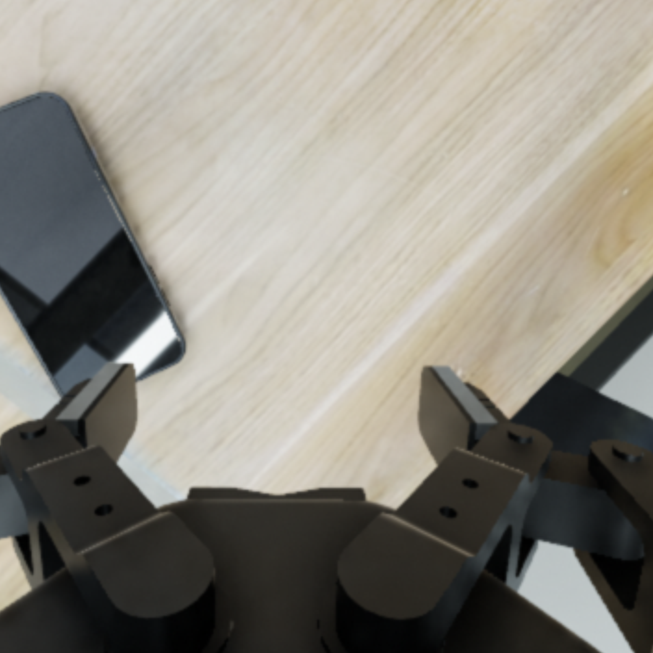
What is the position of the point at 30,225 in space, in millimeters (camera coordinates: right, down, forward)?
(-161, -56, 245)

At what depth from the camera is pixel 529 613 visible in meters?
0.068

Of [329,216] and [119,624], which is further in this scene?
[329,216]

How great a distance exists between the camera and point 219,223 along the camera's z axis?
0.933 ft

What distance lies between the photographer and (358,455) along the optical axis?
35.0 cm

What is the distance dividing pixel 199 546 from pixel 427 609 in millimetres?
27

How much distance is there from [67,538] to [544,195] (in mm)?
345

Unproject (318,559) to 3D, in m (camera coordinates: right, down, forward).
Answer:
(-0.002, 0.033, 0.073)

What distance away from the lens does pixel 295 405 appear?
1.077 ft

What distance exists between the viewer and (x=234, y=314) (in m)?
0.301

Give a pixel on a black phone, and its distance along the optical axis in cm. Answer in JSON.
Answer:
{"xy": [51, 286], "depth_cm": 25.7}

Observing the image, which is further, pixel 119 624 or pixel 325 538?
pixel 325 538

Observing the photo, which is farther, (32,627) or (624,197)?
(624,197)

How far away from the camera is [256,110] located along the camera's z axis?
27.3cm

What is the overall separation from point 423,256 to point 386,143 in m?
0.077

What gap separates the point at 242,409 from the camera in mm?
319

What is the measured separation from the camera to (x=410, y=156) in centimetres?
30.4

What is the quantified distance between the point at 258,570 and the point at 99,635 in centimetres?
2.1
